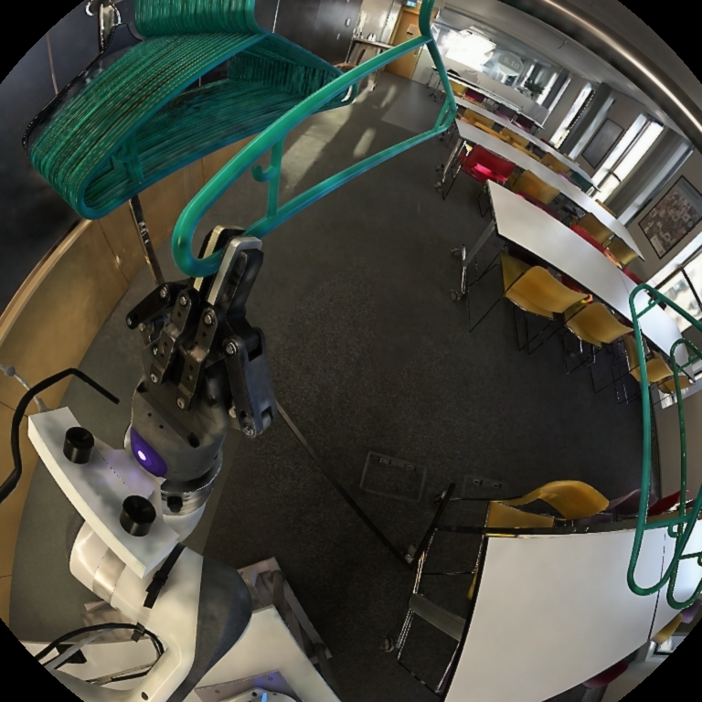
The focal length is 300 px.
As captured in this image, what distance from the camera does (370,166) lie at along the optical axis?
212 mm

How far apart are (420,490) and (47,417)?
63.52 inches

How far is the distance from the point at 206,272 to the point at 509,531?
1071 mm

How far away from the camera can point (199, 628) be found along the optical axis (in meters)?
0.141

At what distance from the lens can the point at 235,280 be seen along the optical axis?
13.7 cm

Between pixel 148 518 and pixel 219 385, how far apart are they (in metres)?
0.094

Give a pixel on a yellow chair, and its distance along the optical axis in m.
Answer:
(573, 494), 0.929 m

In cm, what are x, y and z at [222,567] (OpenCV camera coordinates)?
(-11.3, 19.1, 20.4)

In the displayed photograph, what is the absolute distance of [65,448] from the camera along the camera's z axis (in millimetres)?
125

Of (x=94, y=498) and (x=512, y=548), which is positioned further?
(x=512, y=548)

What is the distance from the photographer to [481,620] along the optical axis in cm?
59.3

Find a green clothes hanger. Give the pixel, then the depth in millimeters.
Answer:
(687, 344), 273 millimeters

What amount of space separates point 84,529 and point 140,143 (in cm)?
37.9

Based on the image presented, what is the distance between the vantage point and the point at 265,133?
0.335 feet

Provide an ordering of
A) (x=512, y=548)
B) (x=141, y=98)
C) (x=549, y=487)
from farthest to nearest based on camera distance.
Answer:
(x=549, y=487)
(x=512, y=548)
(x=141, y=98)

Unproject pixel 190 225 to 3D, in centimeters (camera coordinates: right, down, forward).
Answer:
(-6.2, -4.8, 9.9)

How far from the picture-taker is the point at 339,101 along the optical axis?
34.5 centimetres

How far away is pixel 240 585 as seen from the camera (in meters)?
0.194

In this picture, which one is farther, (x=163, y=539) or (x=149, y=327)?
(x=149, y=327)
